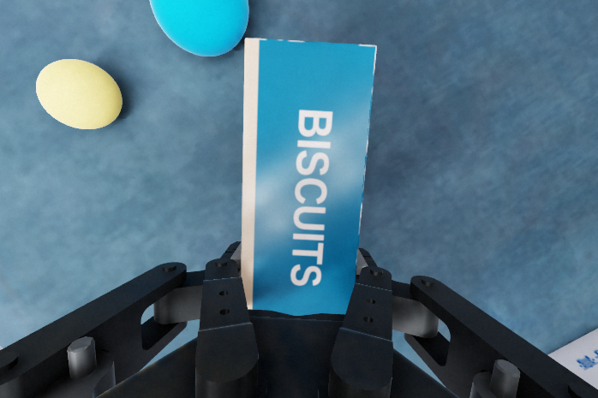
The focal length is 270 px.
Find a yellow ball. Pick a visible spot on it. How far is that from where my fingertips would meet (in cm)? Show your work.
Where the fingertips would meet: at (298, 257), depth ≈ 14.9 cm
Yellow ball: at (71, 97), depth ≈ 17.6 cm
Ahead = object depth - fingertip depth = 17.6 - 14.9 = 2.7 cm
Right of the fingertips ≈ -15.0 cm
Down from the fingertips ≈ -9.8 cm
Straight-line distance = √(ahead² + right² + down²) = √(2.7² + (-15.0)² + (-9.8)²) = 18.1 cm
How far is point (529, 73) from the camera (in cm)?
20.9
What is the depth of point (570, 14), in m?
0.201
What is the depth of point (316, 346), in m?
0.068
